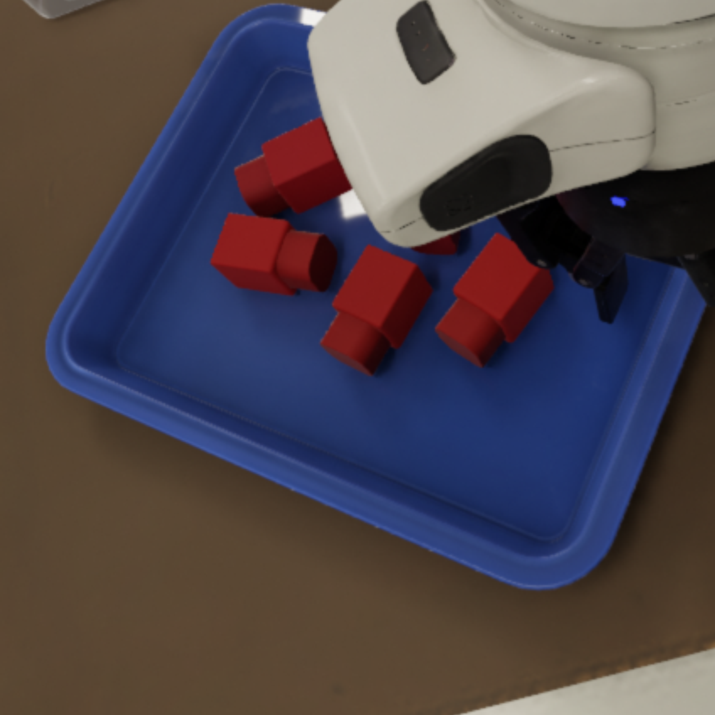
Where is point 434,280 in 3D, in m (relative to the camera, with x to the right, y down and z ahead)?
(0.043, -0.042, 0.454)

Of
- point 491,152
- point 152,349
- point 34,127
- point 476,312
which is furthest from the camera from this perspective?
point 34,127

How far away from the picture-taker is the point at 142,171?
515 mm

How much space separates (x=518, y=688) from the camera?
367 millimetres

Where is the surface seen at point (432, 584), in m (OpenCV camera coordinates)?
(0.037, 0.110, 0.398)

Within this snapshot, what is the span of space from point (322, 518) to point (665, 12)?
1.073ft

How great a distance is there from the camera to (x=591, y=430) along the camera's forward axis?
0.39 m

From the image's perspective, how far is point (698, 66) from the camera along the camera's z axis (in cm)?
15.7

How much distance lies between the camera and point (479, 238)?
454 millimetres

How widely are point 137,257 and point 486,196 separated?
0.36m

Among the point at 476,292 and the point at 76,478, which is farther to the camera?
the point at 76,478

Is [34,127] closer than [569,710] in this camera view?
No

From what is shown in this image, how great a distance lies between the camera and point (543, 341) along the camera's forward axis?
0.42 metres

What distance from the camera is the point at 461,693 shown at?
1.232ft

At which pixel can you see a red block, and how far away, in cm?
[245,240], 46.5 cm

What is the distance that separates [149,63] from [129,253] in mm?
163

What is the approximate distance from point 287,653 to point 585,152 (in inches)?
12.23

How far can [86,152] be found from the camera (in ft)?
1.91
